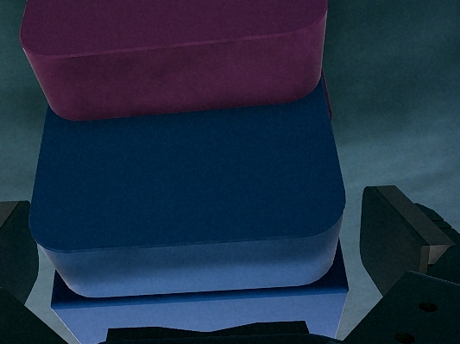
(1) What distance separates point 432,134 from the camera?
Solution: Approx. 0.175 meters.
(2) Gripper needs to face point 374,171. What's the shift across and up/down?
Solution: Right 0.060 meters / up 0.001 meters.
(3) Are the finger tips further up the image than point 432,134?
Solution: No.
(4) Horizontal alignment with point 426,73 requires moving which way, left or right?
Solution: Right.
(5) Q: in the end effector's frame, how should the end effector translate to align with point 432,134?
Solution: Right 0.073 meters / up 0.016 meters.
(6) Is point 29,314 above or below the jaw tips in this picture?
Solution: Below.
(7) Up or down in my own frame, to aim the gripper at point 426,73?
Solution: Up.
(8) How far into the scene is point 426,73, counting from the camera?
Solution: Approx. 0.154 meters.
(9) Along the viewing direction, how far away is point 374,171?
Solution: Approx. 0.192 meters.
